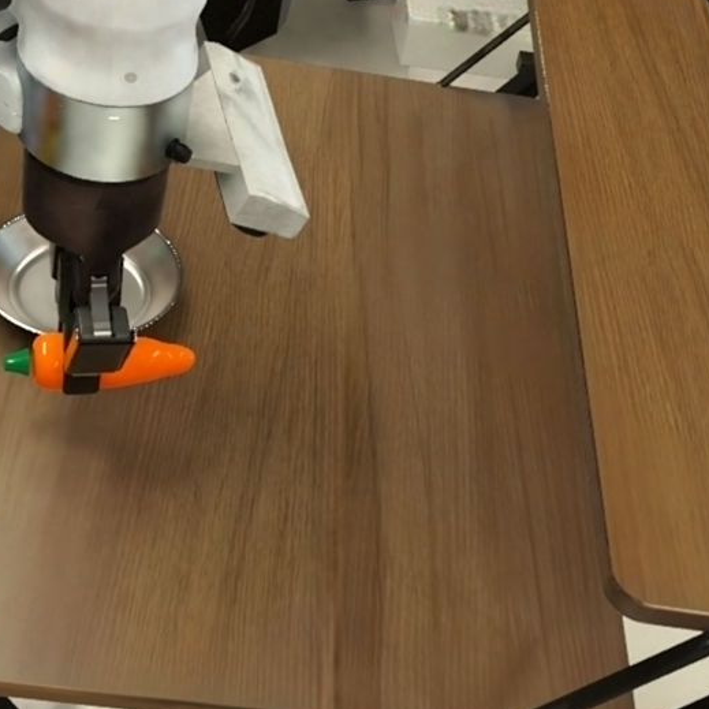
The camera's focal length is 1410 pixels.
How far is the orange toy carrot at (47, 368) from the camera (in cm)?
84.6
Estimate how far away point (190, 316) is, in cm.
96.5
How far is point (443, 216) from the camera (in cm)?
108.8
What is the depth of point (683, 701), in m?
1.636
